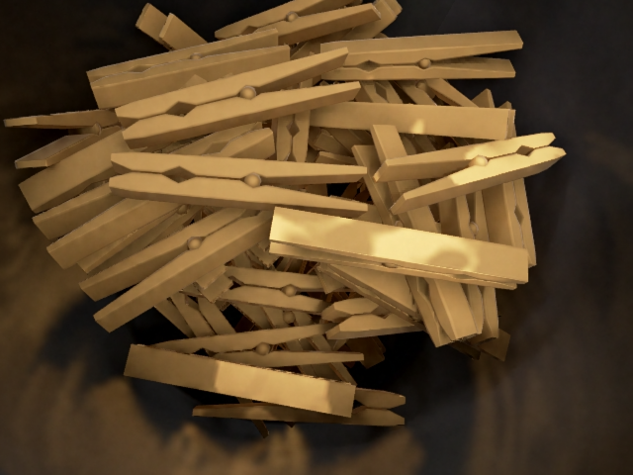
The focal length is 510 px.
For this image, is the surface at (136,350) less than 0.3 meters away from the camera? yep
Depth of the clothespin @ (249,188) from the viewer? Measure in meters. The distance from the camera to the clothespin @ (249,188) is 0.156 meters.
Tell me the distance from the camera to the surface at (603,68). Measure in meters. The surface at (603,68) lies at roughly 0.179 meters from the camera.
